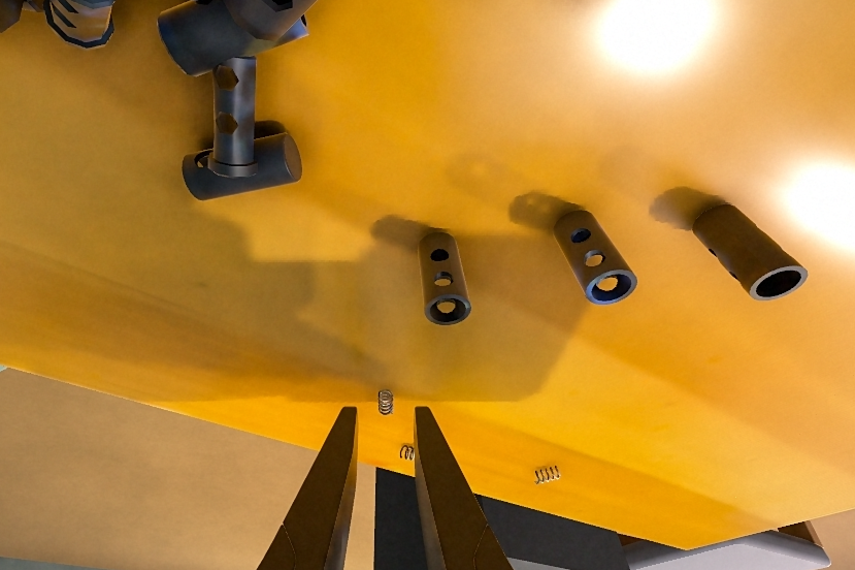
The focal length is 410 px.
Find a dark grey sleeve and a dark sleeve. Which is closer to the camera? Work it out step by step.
Dark grey sleeve: pixel (287, 164), depth: about 6.7 cm
Dark sleeve: pixel (444, 256), depth: about 8.8 cm
Comparison: 6.7 < 8.8
Answer: dark grey sleeve
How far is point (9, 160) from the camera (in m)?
0.076
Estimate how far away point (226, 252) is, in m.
0.090
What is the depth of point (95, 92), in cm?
6.7
